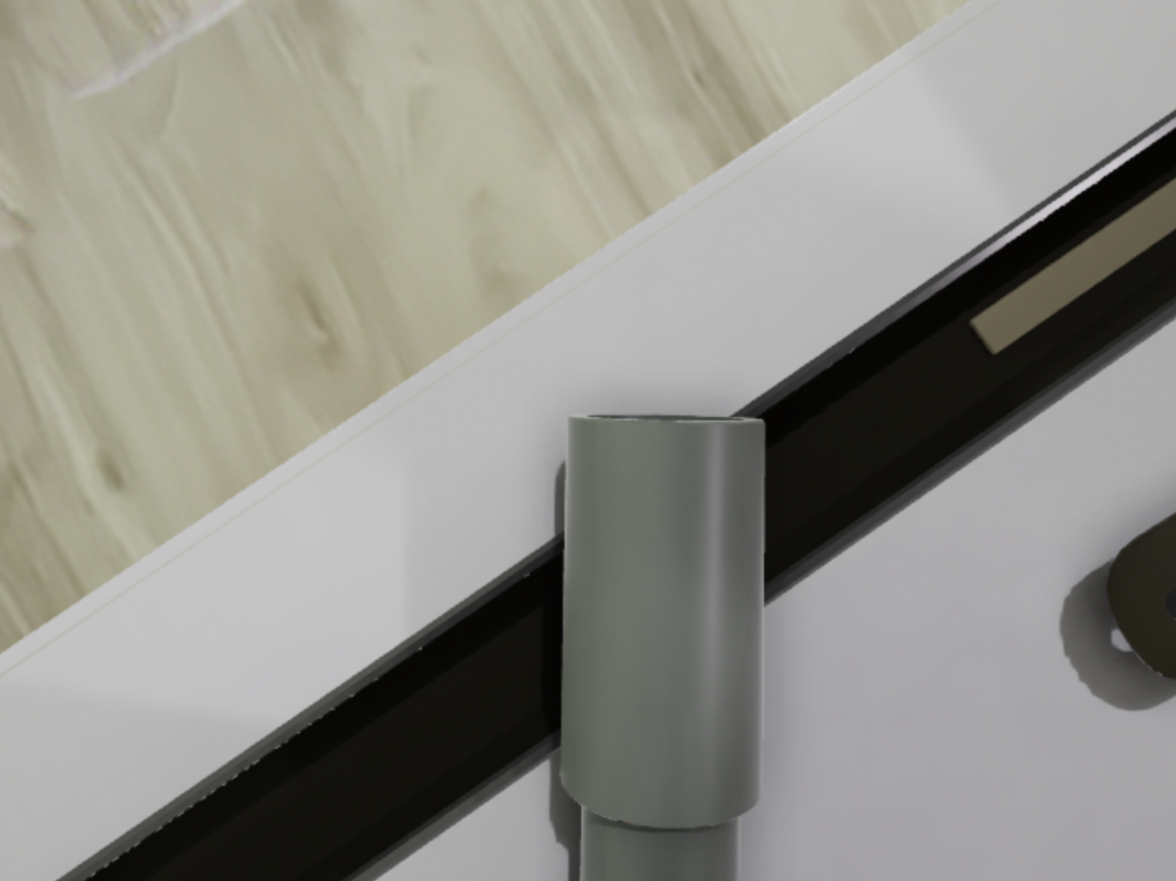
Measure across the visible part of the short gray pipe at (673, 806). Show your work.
Real size ≈ 2.1 cm
Endpoints: (581, 805), (752, 808)
Apparent size = √((752 - 581)² + (808 - 805)²) = 171 px
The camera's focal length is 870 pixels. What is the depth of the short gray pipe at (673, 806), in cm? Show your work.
Depth = focal length · real size / apparent size = 870 · 2.1 / 171 = 10.7 cm
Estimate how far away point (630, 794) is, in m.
0.104
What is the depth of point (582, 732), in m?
0.109
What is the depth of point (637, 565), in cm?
10.5
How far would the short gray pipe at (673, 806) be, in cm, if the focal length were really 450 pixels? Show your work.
Depth = focal length · real size / apparent size = 450 · 2.1 / 171 = 5.5 cm
